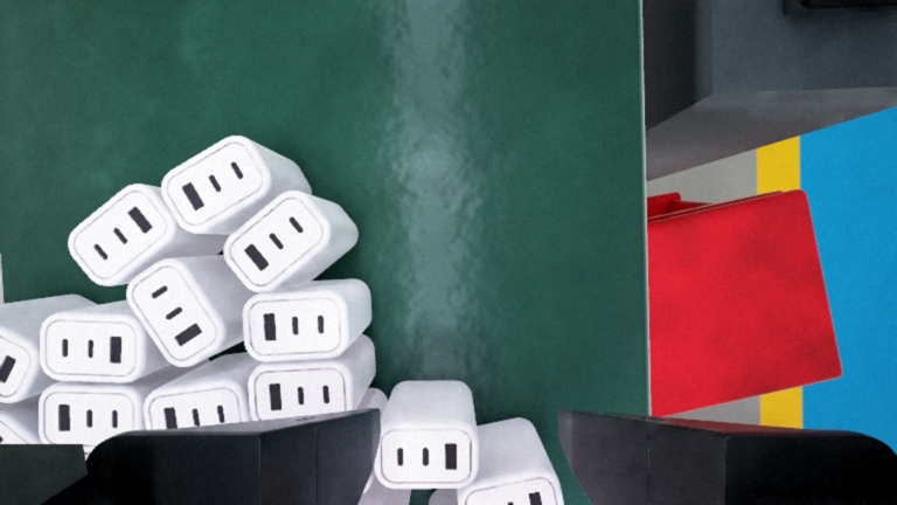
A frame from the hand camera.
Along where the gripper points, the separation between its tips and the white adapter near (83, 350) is 3 cm.
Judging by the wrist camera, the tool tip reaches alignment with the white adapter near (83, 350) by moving up.
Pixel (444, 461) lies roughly 5 cm from the fingertips.
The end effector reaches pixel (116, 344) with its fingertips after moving 15 cm to the left, 2 cm up and 3 cm forward.
